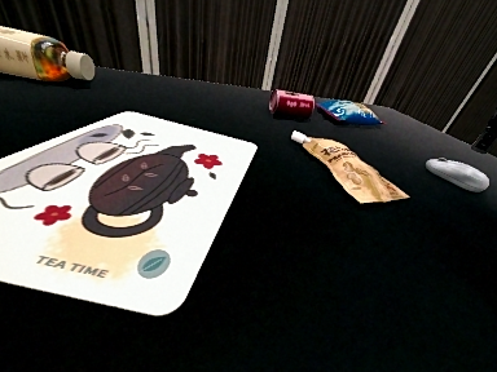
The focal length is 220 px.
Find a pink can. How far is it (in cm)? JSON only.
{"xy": [300, 107], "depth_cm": 48.5}
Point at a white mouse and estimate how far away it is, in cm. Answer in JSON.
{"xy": [461, 173], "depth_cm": 39.7}
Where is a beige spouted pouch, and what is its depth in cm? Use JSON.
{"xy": [346, 165], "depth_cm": 31.7}
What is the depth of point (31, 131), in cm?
24.5
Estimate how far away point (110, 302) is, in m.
0.13
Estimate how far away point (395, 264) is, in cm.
21.1
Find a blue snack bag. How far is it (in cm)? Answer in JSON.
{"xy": [346, 114], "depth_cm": 55.7}
